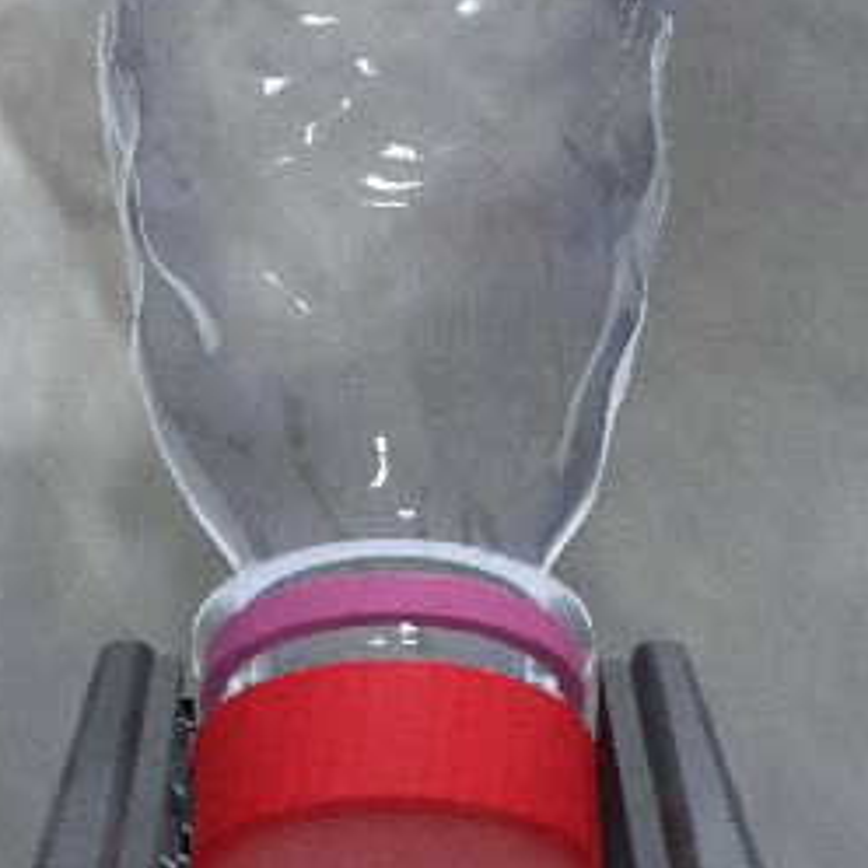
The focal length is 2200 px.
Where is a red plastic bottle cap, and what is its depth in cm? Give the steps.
Location: (481, 834)
Edges: (192, 812), (597, 812)
Apparent size = 597 - 192 = 405 px
Physical size: about 2.9 cm
Distance from the camera = focal length * physical size / apparent size = 2200 * 2.9 / 405 = 15.8 cm
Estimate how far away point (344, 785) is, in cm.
14.8
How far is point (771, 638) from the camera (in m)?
0.207
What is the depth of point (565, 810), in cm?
15.3
